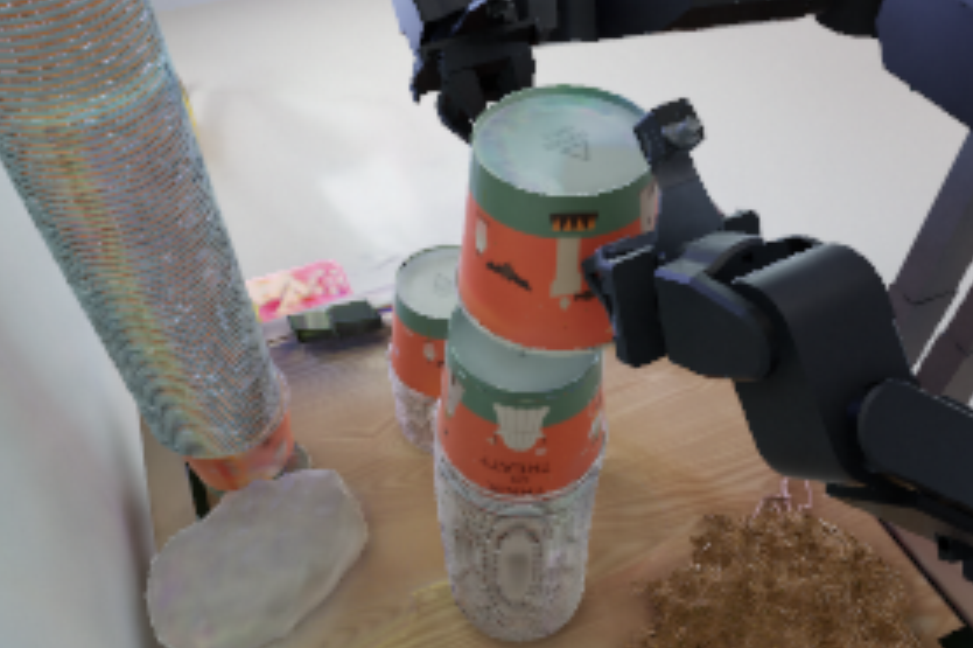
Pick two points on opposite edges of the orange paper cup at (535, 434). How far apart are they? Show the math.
True span ≈ 14.1 cm
Endpoints: (441, 434), (602, 434)
Span in pixels = 602 - 441 = 161 px
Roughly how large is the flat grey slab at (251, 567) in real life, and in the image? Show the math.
True span ≈ 27.5 cm
Endpoints: (161, 640), (348, 490)
Span in pixels = √((348 - 161)² + (640 - 490)²) = 240 px
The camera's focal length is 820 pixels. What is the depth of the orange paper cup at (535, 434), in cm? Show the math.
Depth = focal length × true span / span in pixels = 820 × 14.1 / 161 = 71.8 cm
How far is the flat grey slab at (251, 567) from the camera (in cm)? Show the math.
Depth = focal length × true span / span in pixels = 820 × 27.5 / 240 = 94.0 cm
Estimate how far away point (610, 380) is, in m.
1.217
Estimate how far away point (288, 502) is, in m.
1.017
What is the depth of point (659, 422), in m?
1.164
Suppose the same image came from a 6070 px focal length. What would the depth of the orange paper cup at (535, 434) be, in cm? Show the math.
Depth = focal length × true span / span in pixels = 6070 × 14.1 / 161 = 531.6 cm
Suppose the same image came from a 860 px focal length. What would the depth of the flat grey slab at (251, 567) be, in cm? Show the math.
Depth = focal length × true span / span in pixels = 860 × 27.5 / 240 = 98.5 cm
